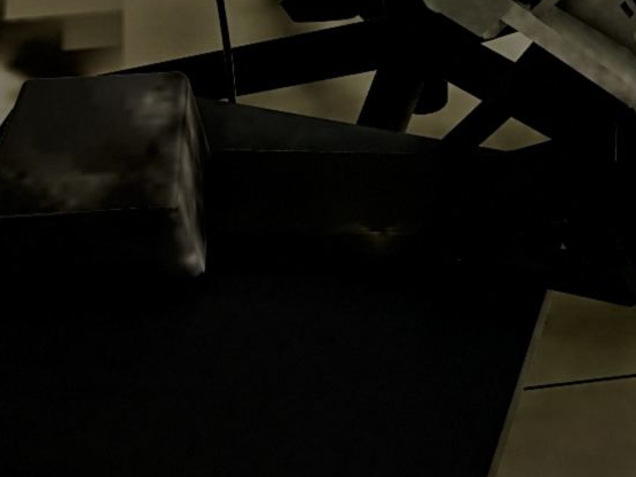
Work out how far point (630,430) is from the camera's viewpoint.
141.6 cm from the camera.
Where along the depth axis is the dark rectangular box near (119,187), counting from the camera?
It's about 66.7 cm away.
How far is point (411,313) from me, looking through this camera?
It's about 67.5 cm away.
